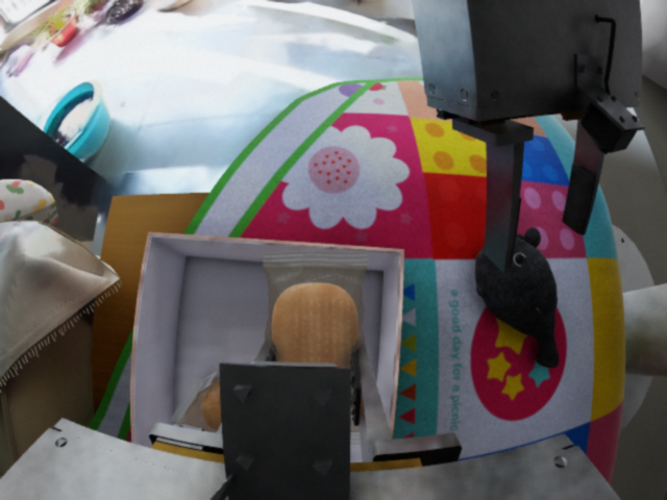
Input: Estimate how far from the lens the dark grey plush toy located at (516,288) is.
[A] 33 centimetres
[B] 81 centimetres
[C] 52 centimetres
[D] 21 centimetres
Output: D
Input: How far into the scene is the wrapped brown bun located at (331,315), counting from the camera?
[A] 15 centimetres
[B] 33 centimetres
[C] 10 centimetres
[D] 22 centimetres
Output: A
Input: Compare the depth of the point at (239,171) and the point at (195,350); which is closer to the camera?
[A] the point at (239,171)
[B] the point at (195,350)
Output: B
